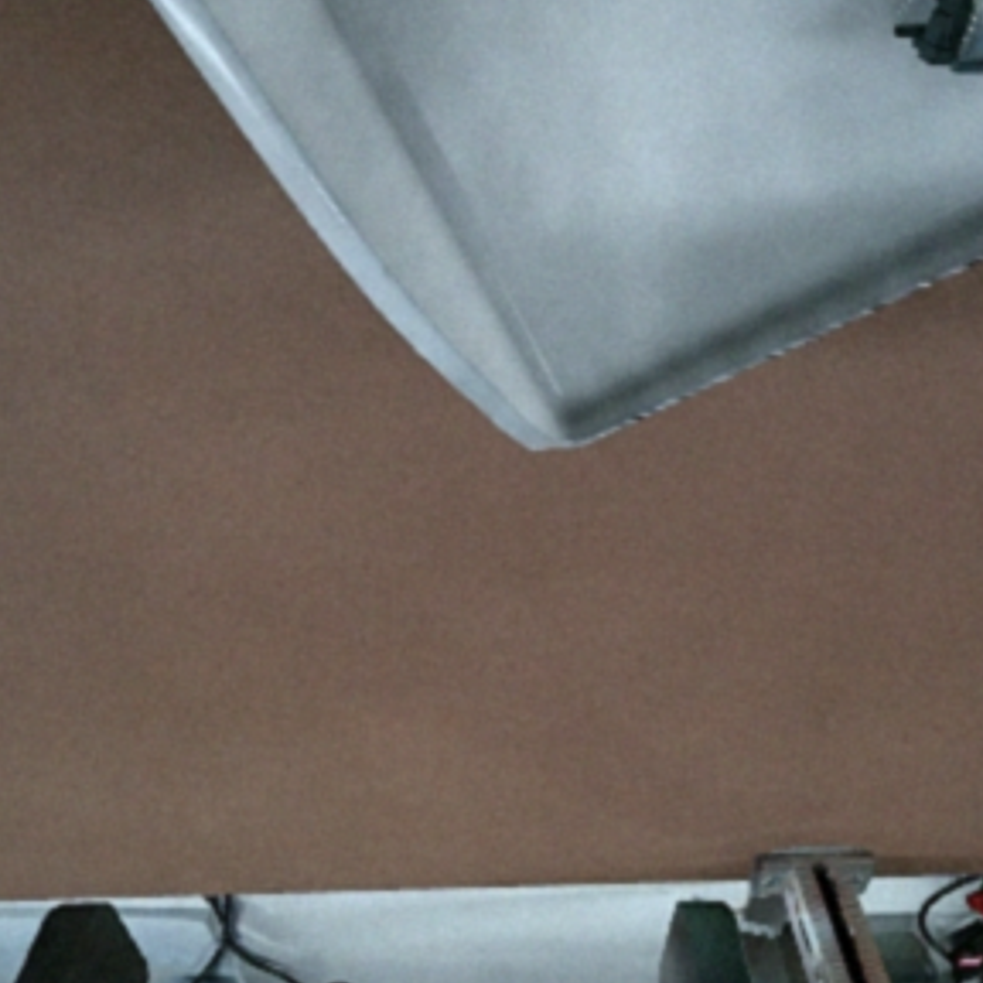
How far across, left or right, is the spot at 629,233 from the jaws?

1.6 in right

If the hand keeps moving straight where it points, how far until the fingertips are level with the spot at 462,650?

10.3 in

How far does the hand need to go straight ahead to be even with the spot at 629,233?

4.1 in

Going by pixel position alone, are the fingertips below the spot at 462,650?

yes

